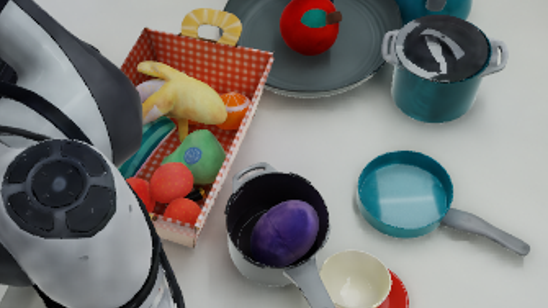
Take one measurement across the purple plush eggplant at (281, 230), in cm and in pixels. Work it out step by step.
Physical size ≈ 6.2 cm
Edge pixels: (265, 214), (304, 253)
Size in the image = sqrt((304 - 265)^2 + (253 - 214)^2) = 55 px
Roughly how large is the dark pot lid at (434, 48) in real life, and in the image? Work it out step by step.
Physical size ≈ 11.2 cm
Edge pixels: (394, 48), (487, 48)
Size in the image = 487 - 394 = 93 px
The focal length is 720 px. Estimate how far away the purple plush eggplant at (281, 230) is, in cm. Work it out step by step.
Depth = focal length * physical size / size in the image = 720 * 6.2 / 55 = 81.2 cm
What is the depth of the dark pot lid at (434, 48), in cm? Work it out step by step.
Depth = focal length * physical size / size in the image = 720 * 11.2 / 93 = 86.7 cm
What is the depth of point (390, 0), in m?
1.017
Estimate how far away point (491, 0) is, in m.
1.045
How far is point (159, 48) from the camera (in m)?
0.949
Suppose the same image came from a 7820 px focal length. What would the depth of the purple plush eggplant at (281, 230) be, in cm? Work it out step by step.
Depth = focal length * physical size / size in the image = 7820 * 6.2 / 55 = 881.5 cm
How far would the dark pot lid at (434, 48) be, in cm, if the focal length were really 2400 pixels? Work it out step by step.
Depth = focal length * physical size / size in the image = 2400 * 11.2 / 93 = 289.0 cm
